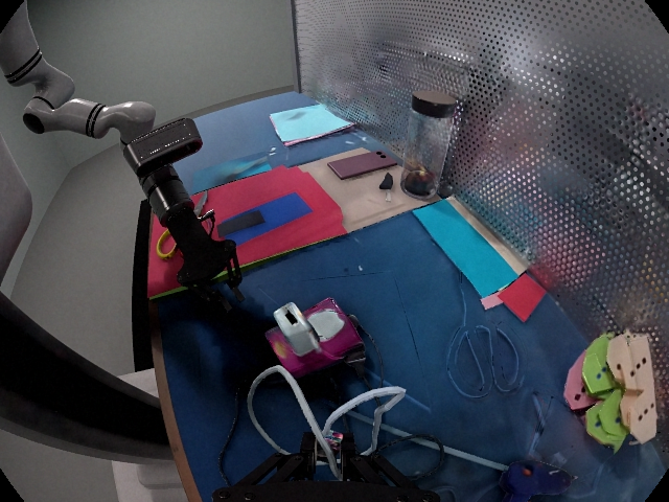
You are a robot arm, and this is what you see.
how far is the turquoise paper rectangle at (488, 268) from the perforated metal screen at (570, 315) in real life
In millimeters, please.
169

Give the depth of the turquoise paper rectangle at (488, 268) relative to the camera. In millimeters, please.
397

Please report the distance between the lens and the cream paper craft at (631, 342). In millimeters, please.
182

From this vantage point, how far off is the perforated metal screen at (570, 315) (millimeters)?
319

How far does the spot at (202, 241) sit from the spot at (364, 494) (millimeters)?
324

